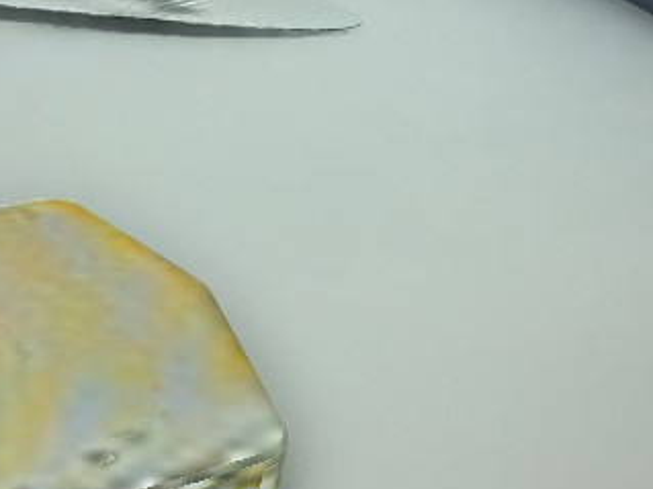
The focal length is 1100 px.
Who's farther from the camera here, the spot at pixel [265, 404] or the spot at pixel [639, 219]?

The spot at pixel [639, 219].

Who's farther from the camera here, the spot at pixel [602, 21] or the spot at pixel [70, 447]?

The spot at pixel [602, 21].

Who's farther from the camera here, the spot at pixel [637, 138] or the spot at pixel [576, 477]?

The spot at pixel [637, 138].

